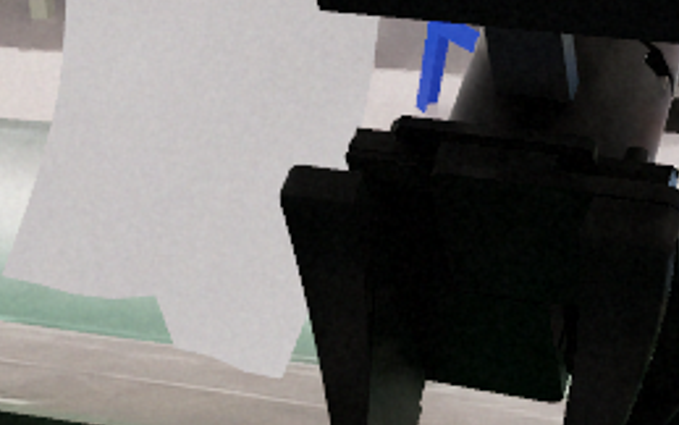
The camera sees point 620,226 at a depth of 405 millimetres.
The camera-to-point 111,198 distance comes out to 589 millimetres.
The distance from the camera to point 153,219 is 592 millimetres.
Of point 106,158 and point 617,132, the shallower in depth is point 617,132.
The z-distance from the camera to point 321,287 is 444 millimetres.
